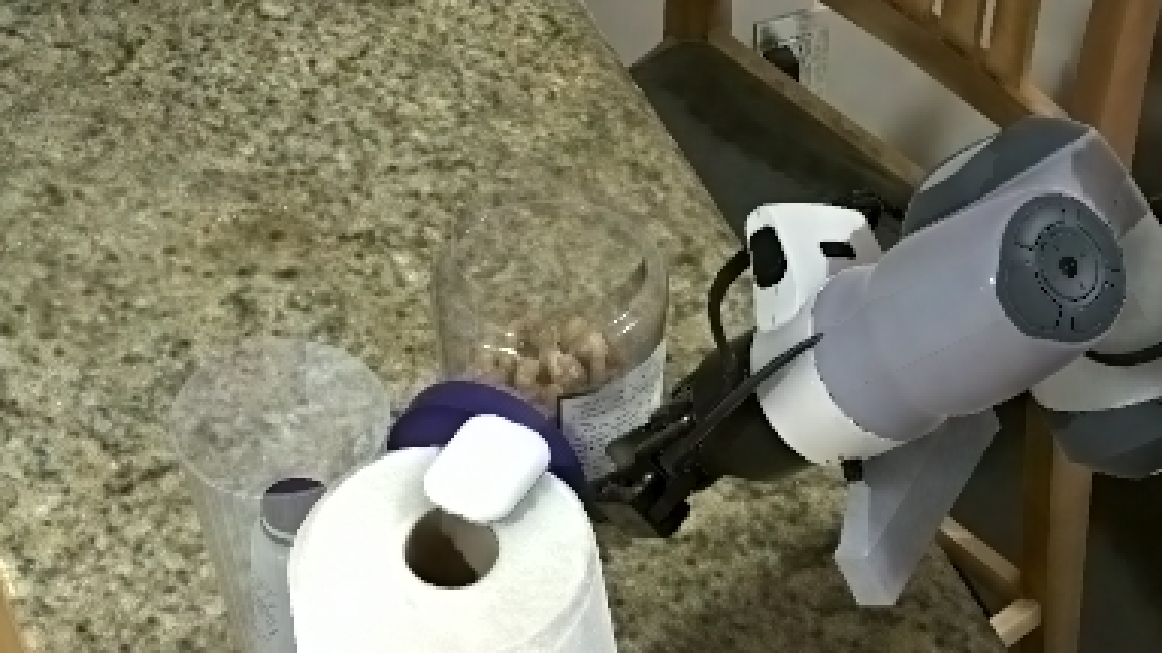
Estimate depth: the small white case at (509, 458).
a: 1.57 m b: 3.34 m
a: 1.57 m
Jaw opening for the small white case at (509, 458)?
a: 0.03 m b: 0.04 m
b: 0.04 m
